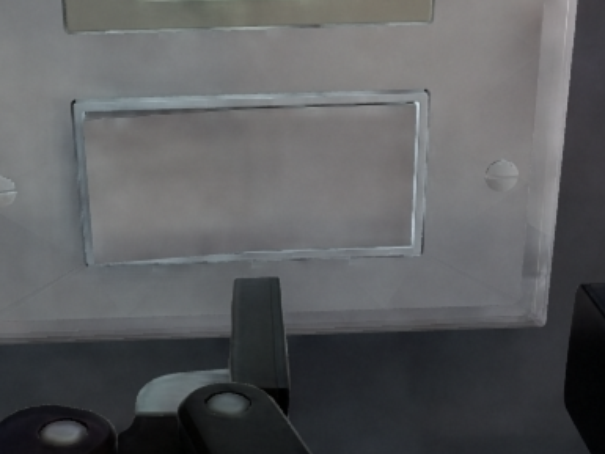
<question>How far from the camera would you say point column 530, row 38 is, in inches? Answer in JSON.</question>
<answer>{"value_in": 8.0}</answer>
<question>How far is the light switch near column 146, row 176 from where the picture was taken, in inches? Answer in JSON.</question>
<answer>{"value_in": 8.0}</answer>
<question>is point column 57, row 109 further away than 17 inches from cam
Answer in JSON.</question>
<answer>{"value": false}</answer>
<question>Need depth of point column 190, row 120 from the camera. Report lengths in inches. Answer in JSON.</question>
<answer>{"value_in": 7.9}</answer>
